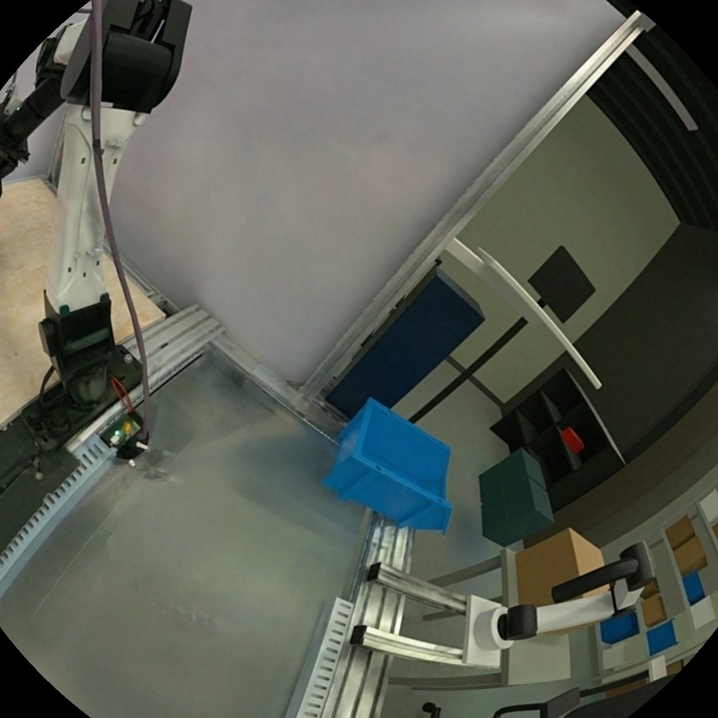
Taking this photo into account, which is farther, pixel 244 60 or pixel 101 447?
pixel 244 60

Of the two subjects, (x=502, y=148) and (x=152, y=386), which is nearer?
(x=502, y=148)

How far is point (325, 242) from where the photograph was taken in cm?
45.9

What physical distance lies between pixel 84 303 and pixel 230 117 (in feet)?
1.292

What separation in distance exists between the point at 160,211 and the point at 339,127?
39.7 cm

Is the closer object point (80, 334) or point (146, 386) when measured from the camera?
point (80, 334)

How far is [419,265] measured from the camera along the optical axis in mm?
428

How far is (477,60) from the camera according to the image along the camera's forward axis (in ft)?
0.888

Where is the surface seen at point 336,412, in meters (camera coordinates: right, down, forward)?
(-0.046, 0.111, 0.630)

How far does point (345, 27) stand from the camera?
277 millimetres

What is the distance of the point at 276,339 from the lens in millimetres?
562

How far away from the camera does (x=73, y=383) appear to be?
24.6 centimetres

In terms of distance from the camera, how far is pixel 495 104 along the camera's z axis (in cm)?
30.1

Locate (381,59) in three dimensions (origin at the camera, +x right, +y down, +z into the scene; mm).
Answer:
(33, -439, 301)

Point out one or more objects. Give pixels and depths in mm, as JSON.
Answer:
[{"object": "blue bin", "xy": [371, 464], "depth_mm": 422}, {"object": "navy carton", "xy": [450, 320], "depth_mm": 486}]

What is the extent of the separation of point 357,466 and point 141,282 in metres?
0.554

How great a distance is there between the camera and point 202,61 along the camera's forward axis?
1.072 ft

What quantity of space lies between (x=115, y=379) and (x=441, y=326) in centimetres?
50.4
